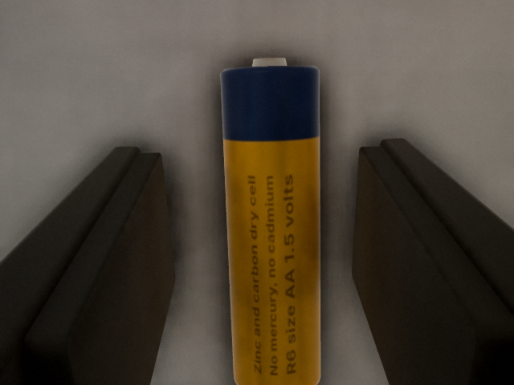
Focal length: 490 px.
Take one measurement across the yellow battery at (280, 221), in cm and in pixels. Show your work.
Physical size ≈ 1.4 cm
Edges: (226, 221), (320, 221)
Apparent size = 320 - 226 = 94 px
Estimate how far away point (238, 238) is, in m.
0.07
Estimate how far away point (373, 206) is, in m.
0.06
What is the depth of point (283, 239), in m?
0.07
